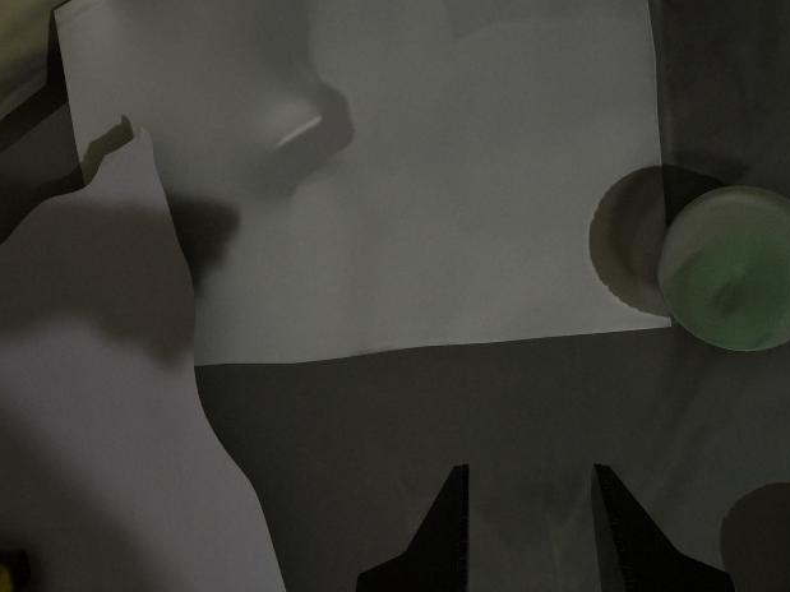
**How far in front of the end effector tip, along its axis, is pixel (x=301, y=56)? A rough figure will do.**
20 centimeters.

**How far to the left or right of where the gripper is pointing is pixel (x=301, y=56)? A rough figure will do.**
Left by 7 centimeters.

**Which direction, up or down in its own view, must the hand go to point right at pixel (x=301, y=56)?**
Up.

